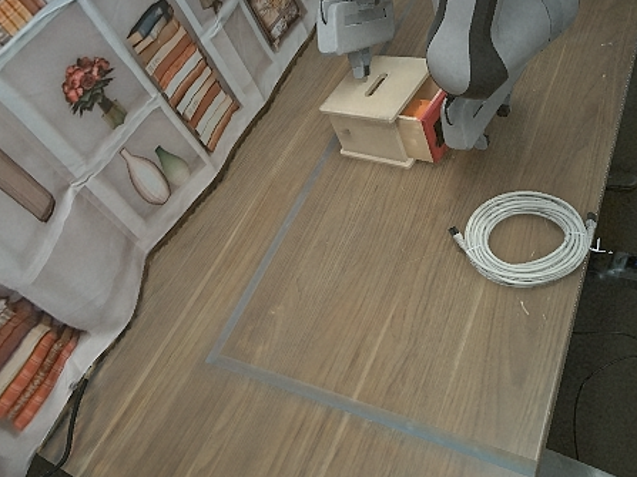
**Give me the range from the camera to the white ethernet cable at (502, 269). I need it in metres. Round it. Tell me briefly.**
Approximately 0.70 m.

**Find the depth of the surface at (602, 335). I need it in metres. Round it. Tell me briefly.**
About 1.49 m.

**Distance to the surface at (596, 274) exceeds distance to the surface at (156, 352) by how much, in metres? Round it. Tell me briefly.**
Looks like 0.70 m.

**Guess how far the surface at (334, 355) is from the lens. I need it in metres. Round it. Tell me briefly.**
Estimated at 0.74 m.

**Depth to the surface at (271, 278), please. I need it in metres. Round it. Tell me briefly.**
0.87 m from the camera.

